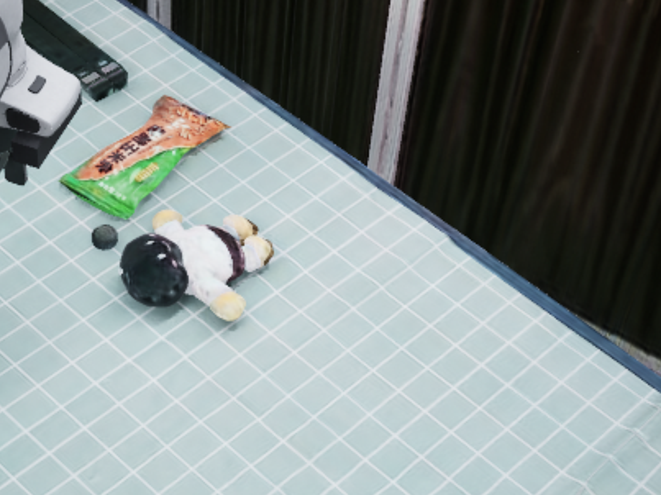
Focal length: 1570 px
Distance (the plush doll at (x=233, y=251), point (x=291, y=323)) (meters) = 0.11
Distance (point (x=319, y=433), point (x=38, y=320)) (meters) = 0.34
Distance (point (x=25, y=5), point (x=176, y=407)) (meters) = 0.68
